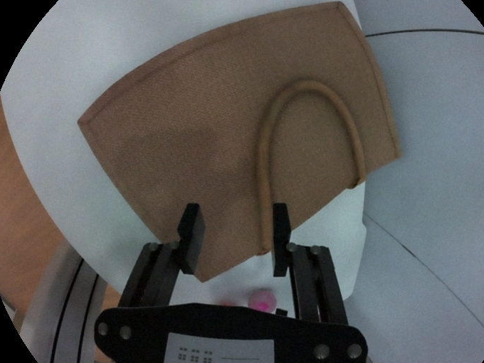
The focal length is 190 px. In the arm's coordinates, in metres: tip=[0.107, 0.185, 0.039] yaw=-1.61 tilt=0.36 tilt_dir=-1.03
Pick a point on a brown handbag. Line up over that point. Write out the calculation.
Brown handbag: at (328, 105)
Where the gripper would land: (213, 154)
Offset right in the image: about 0.143 m
Offset up in the image: about 0.053 m
Image right, in the arm's axes = (cos(yaw), sin(yaw)) = (cos(-1.61), sin(-1.61)) = (-0.039, -0.999)
Image up, in the arm's axes = (-sin(yaw), cos(yaw)) = (0.999, -0.039)
Move = offset right * image right + offset up * image up = 0.143 * (-0.039, -0.999) + 0.053 * (0.999, -0.039) = (0.047, -0.145) m
Target = tip + move = (0.107, 0.185) + (0.047, -0.145) = (0.154, 0.040) m
Length of the move = sqrt(0.047^2 + (-0.145)^2) = 0.152 m
Lined up before the move (within 0.02 m)? 0.152 >= 0.02, so no
